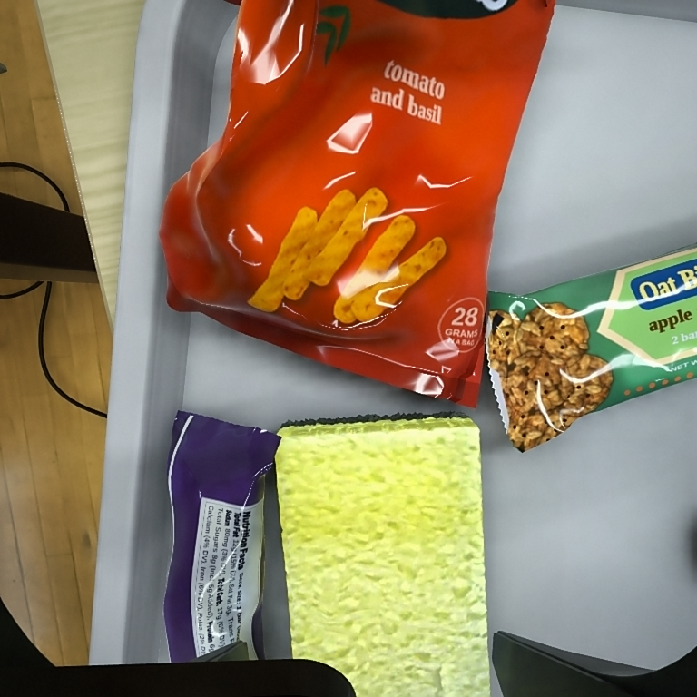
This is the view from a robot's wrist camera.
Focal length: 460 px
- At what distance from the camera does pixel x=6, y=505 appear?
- 37.8 inches
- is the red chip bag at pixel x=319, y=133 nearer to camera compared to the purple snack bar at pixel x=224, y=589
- Yes
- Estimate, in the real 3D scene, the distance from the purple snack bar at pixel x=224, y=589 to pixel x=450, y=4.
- 7.0 inches
